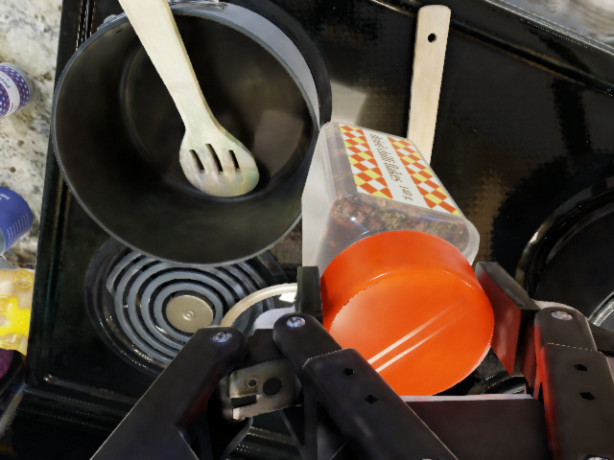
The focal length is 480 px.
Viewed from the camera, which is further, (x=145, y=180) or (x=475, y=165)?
(x=475, y=165)

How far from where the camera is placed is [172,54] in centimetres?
29.0

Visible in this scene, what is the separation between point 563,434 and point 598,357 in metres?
0.03

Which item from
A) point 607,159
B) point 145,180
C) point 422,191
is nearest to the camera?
point 422,191

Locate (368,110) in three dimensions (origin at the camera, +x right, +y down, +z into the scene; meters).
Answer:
(0.056, -0.107, 0.427)

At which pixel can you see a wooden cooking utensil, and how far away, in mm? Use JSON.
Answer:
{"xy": [419, 131], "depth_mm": 418}

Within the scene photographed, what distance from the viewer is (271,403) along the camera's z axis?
4.69 inches

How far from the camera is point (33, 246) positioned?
56.2 centimetres

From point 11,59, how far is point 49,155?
10.9 cm

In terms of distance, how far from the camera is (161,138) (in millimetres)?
422

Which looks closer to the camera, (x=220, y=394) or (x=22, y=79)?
(x=220, y=394)

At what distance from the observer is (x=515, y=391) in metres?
0.57

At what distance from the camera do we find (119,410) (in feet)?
1.99

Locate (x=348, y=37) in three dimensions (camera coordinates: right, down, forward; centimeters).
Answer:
(3.5, -16.1, 39.7)

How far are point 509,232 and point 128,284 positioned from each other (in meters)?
0.43

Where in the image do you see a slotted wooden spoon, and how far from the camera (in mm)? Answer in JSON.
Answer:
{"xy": [176, 71], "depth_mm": 303}

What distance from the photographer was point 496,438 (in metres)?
0.09

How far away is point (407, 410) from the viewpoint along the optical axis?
0.273ft

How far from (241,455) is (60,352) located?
263 millimetres
